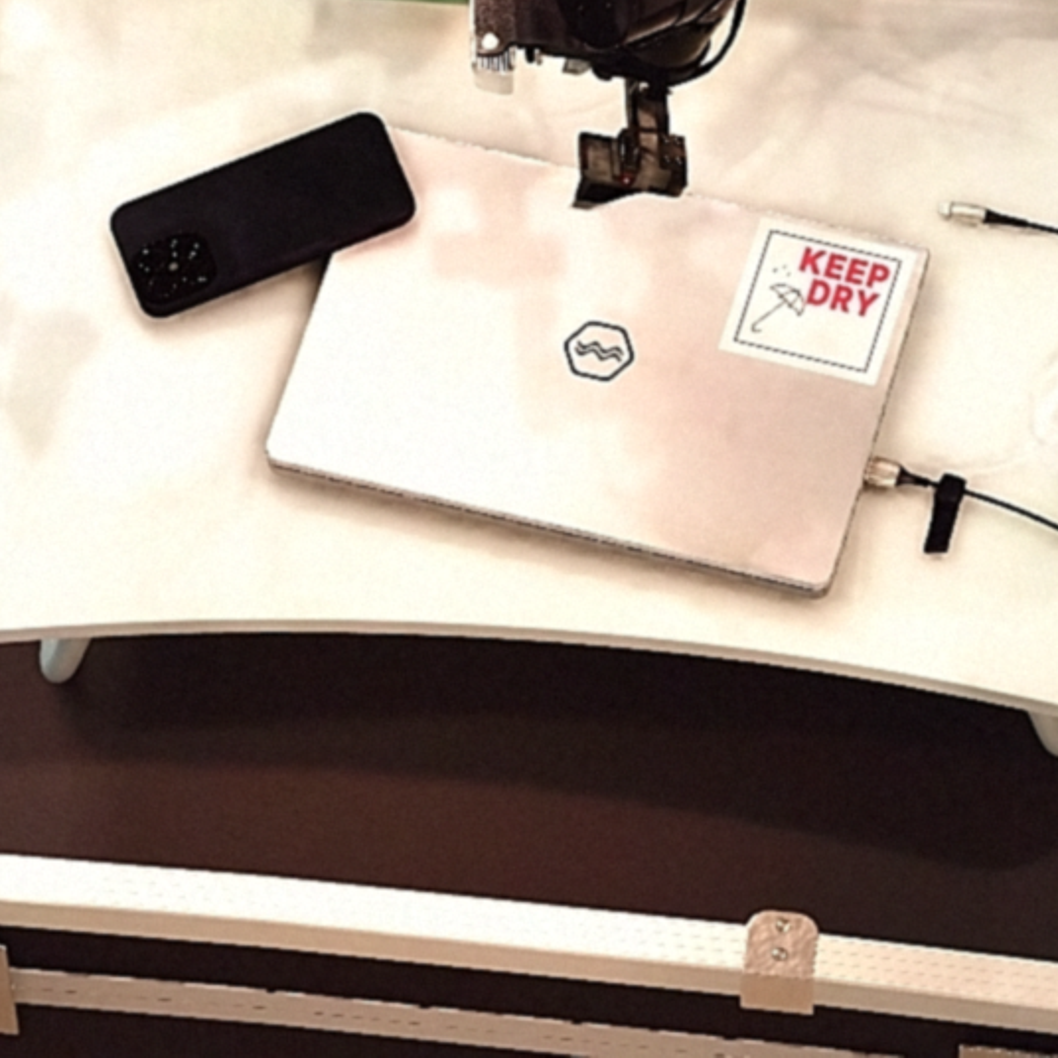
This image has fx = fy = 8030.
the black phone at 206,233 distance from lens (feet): 14.7
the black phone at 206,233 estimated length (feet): 0.5
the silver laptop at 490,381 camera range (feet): 14.5
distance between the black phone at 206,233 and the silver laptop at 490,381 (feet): 0.6
